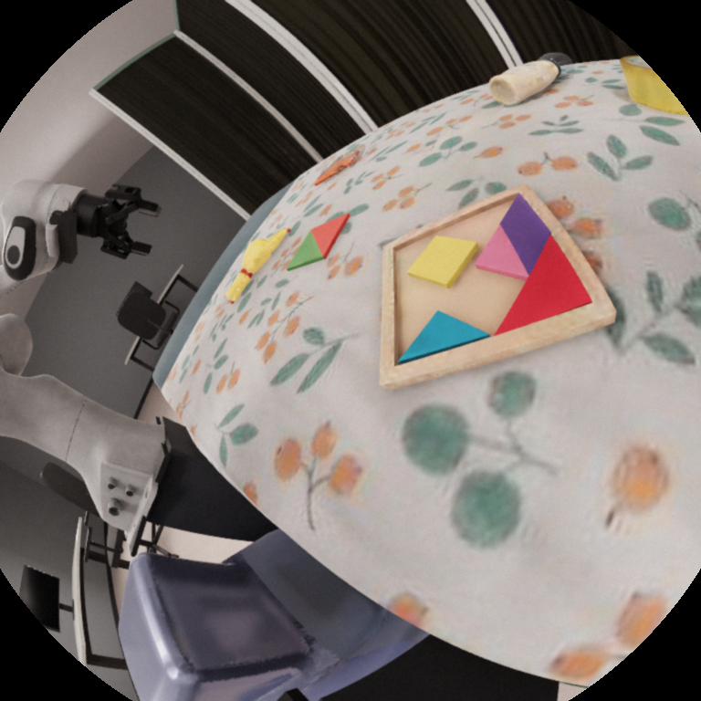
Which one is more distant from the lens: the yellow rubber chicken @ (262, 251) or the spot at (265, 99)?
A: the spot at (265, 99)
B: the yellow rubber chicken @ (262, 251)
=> A
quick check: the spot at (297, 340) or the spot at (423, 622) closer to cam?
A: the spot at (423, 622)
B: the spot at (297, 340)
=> A
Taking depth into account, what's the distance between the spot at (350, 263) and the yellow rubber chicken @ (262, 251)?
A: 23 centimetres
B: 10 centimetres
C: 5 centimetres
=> A
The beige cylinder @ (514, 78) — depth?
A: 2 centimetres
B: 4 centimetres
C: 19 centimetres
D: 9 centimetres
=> C
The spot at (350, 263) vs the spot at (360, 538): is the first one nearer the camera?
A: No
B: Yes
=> A
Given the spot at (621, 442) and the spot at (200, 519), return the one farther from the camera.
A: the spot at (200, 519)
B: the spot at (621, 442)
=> A
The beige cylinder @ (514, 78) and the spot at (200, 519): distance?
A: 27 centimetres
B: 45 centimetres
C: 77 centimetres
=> C
